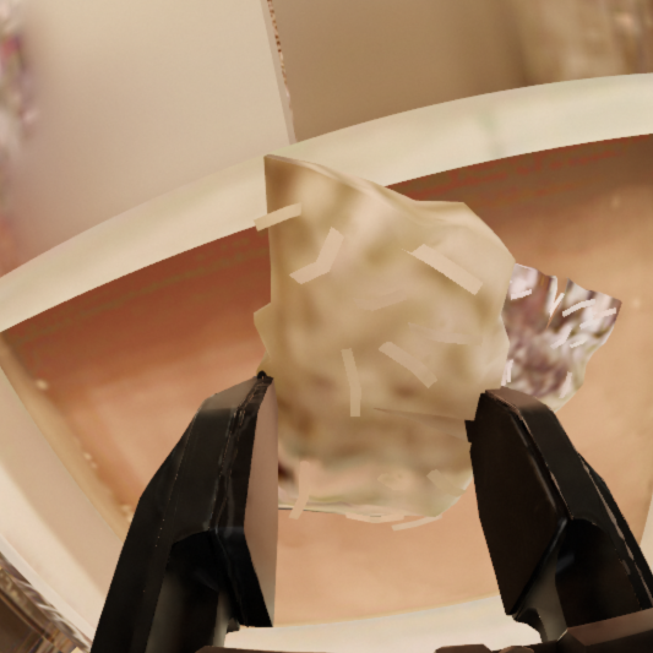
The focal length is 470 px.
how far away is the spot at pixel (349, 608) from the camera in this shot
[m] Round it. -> 0.32
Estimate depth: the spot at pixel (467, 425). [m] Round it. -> 0.10
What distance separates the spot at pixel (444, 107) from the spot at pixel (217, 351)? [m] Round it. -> 0.16
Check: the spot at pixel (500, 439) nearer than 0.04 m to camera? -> no
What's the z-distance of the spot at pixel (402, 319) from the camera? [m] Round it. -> 0.08
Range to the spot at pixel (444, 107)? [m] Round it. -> 0.11
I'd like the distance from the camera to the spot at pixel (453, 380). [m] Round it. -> 0.09
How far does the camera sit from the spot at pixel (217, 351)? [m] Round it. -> 0.23
